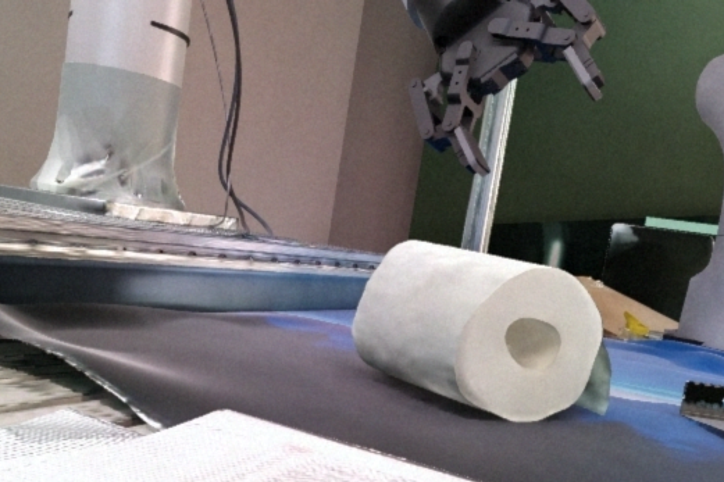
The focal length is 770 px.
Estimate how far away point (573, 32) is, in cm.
53.5
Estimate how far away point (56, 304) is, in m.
0.545
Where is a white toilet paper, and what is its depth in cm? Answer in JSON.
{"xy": [459, 334], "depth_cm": 41.8}
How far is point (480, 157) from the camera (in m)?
0.568
